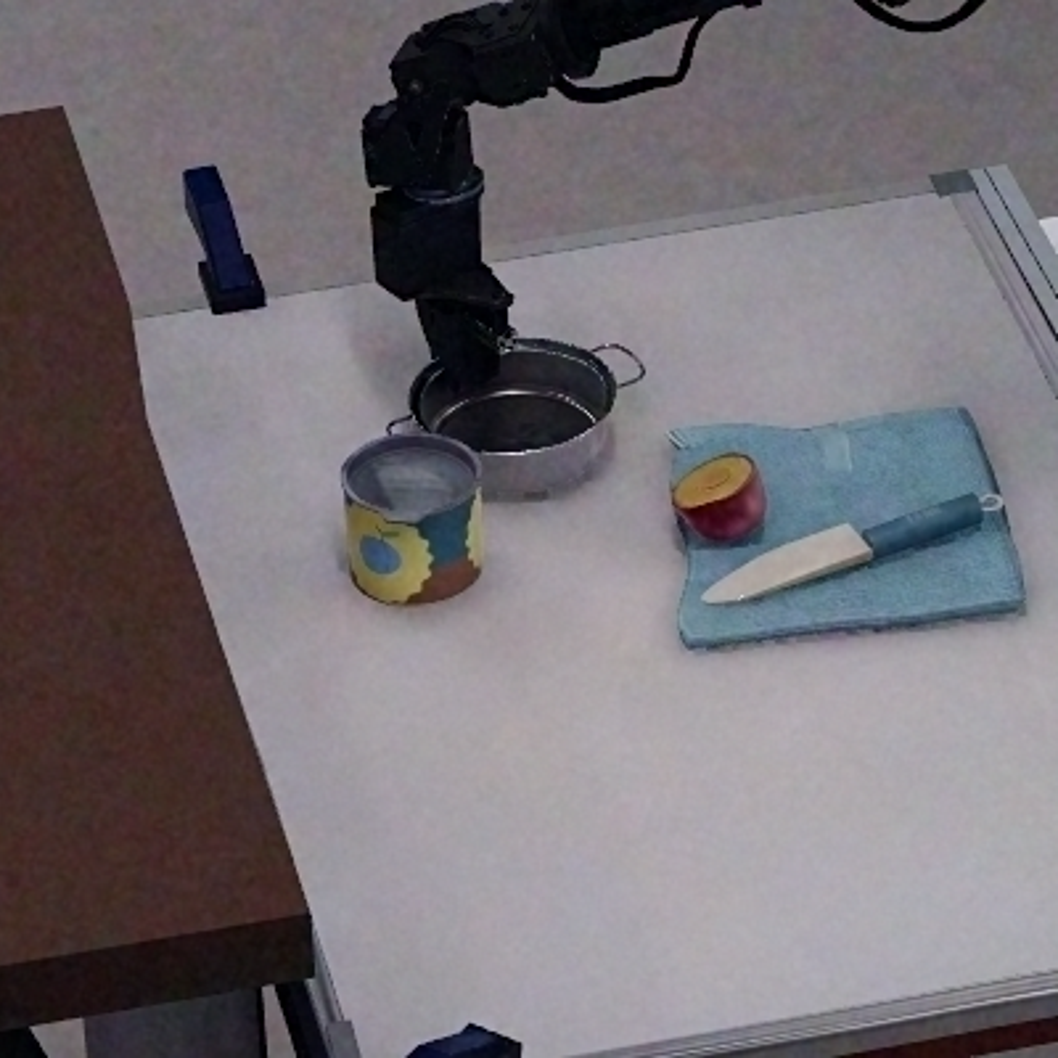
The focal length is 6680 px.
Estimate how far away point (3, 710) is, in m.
2.872
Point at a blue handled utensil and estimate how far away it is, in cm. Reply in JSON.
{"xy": [810, 548], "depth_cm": 309.8}
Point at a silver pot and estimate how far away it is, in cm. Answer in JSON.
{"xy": [548, 379], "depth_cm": 323.1}
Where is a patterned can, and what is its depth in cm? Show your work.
Position in the image: (432, 480)
Opposite edges: (410, 431), (414, 608)
Apparent size = sqrt((414 - 410)**2 + (608 - 431)**2) = 177 px
Actual size ~ 8.5 cm
Depth = focal length * actual size / apparent size = 6680 * 8.5 / 177 = 320.8 cm
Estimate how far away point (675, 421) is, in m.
3.217
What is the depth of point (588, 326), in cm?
328.7
